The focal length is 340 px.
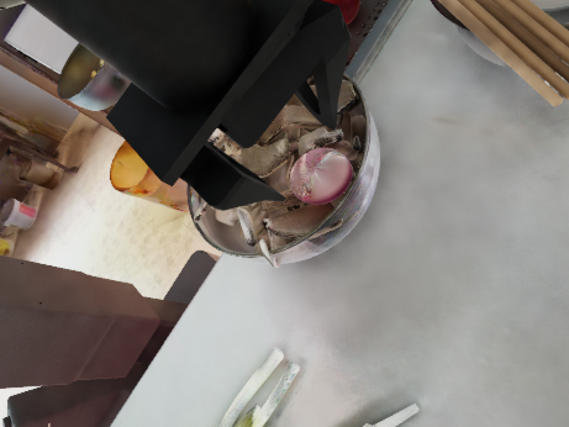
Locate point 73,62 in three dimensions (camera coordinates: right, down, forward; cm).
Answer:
(-39.5, -28.2, 66.1)

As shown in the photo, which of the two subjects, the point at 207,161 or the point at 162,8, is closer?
the point at 162,8

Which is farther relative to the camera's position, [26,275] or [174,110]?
[26,275]

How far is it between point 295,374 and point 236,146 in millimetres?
207

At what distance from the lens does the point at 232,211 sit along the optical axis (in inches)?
12.34

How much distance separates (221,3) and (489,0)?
204 millimetres

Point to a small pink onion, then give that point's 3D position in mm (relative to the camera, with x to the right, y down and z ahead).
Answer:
(326, 179), at (29, -23, 232)

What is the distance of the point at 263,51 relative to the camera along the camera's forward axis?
0.130 m

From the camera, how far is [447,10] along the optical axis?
9.79 inches

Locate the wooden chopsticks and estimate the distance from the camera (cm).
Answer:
(538,84), 19.2 cm

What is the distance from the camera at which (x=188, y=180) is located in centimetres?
16.4

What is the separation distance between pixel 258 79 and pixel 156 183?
1325mm

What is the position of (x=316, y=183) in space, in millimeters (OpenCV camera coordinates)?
(23, -20, 235)

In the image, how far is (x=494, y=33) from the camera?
22.0 cm

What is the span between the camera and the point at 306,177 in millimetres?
239

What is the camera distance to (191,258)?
117.9cm

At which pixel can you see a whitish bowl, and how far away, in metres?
(362,200), 0.251 metres

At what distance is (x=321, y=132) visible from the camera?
0.853ft

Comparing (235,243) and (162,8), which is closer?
(162,8)

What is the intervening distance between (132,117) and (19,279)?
62.2 cm
